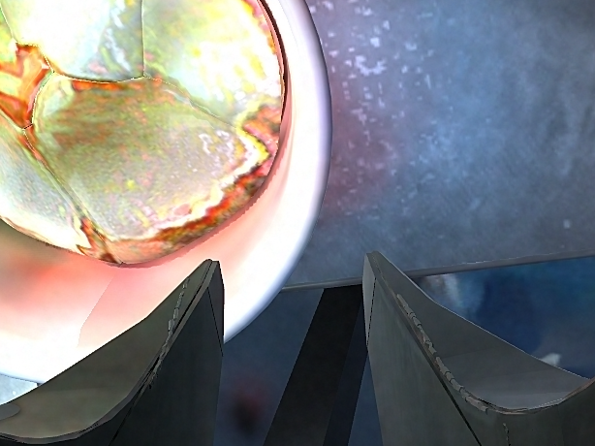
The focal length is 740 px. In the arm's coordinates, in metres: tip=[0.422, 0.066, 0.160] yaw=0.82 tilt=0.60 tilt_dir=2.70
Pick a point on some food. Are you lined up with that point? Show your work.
Food: pixel (54, 1)
Where the gripper would land, going straight down: (369, 109)
Gap right in the image ≈ -0.089 m
Gap up in the image ≈ 0.044 m
Image right, in the arm's axes = (cos(yaw), sin(yaw)) = (cos(0.82), sin(0.82)) = (0.682, 0.731)
Image up, in the arm's axes = (-sin(yaw), cos(yaw)) = (-0.731, 0.682)
Move = gap right * image right + gap up * image up = -0.089 * (0.682, 0.731) + 0.044 * (-0.731, 0.682) = (-0.093, -0.035) m
Goal = tip + move = (0.422, 0.066) + (-0.093, -0.035) = (0.329, 0.031) m
Distance to move = sqrt((-0.093)^2 + (-0.035)^2) = 0.099 m
Lined up (within 0.02 m)? 0.099 >= 0.02, so no
